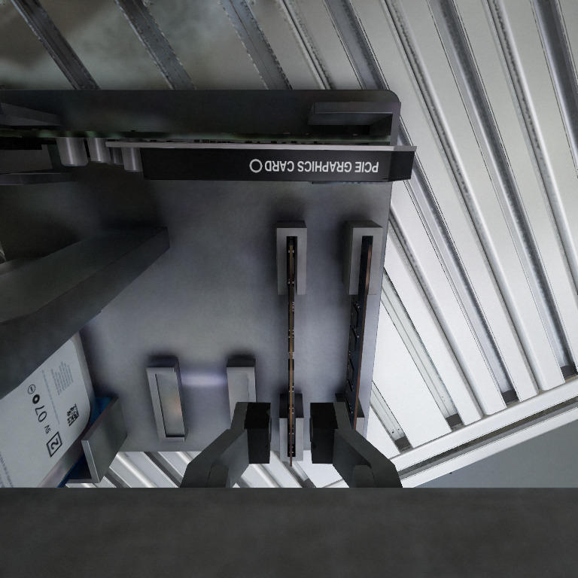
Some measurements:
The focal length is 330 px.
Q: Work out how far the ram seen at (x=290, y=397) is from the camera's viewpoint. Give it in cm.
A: 17.8 cm from the camera.
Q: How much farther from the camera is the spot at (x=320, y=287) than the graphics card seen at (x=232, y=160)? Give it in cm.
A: It's 9.5 cm farther away.
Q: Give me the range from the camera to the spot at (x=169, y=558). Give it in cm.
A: Roughly 7.4 cm from the viewpoint.
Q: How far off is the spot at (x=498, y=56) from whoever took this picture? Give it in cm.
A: 15.6 cm or so.
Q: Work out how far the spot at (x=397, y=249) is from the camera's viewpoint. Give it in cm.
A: It's 18.9 cm away.
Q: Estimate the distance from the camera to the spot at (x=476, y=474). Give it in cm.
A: Depth: 133.8 cm.
